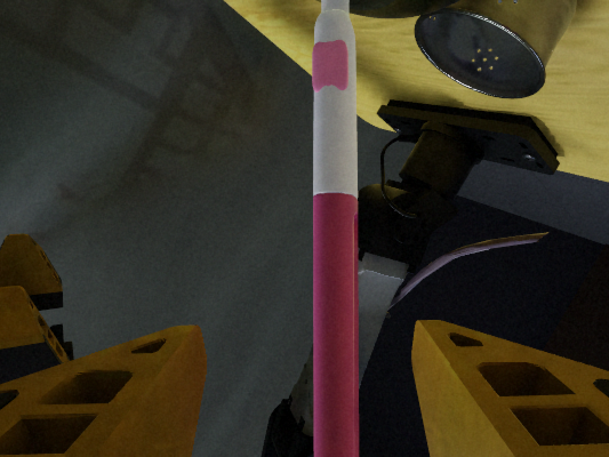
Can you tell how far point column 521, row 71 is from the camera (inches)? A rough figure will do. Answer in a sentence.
Point column 521, row 71 appears at a camera distance of 10 inches.

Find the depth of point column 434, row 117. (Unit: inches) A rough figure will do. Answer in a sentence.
In this image, the depth of point column 434, row 117 is roughly 17 inches.

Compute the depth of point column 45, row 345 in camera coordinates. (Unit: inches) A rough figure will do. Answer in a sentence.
The distance from the camera to point column 45, row 345 is 11 inches.

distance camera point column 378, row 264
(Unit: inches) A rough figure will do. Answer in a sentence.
Point column 378, row 264 has a depth from the camera of 16 inches.

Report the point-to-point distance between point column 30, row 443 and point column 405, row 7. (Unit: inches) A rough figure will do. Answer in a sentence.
The distance from point column 30, row 443 to point column 405, row 7 is 6 inches.

